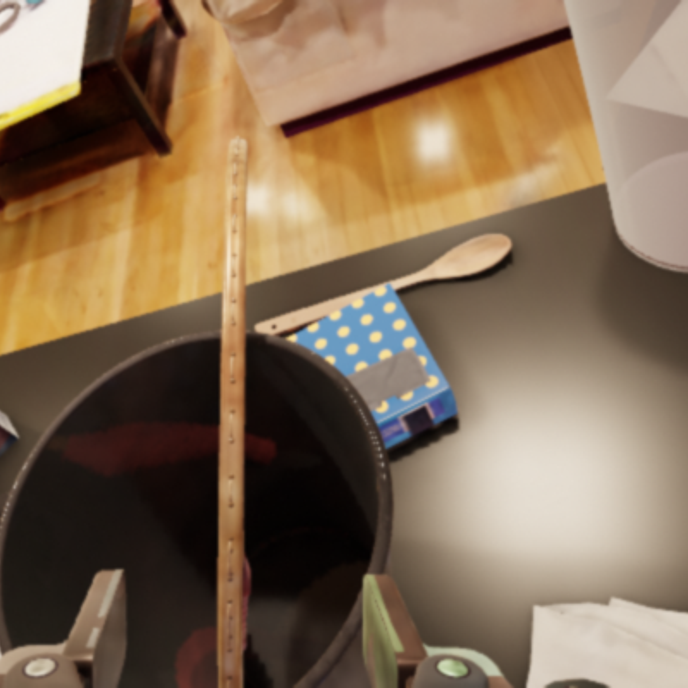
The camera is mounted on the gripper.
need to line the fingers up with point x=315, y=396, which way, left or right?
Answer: For point x=315, y=396, it's right.
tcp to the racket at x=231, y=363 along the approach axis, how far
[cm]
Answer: 5.9 centimetres ahead.
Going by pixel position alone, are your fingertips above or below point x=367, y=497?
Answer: In the frame, the fingertips are below point x=367, y=497.
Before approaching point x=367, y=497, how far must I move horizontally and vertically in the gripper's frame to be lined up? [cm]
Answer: To line the gripper up with point x=367, y=497 in its own frame, it should move 9.5 centimetres to the right and 9.8 centimetres down.
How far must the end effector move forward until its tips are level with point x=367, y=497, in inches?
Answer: Close to 14.4 inches.
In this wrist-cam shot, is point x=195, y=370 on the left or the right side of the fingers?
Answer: Easy: left.
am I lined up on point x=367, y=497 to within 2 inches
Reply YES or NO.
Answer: NO
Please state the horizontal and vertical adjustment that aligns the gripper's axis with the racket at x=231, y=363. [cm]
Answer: The gripper should go 0.4 centimetres to the left and 5.0 centimetres up.
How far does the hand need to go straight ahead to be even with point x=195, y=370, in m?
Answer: Looks like 0.382 metres.
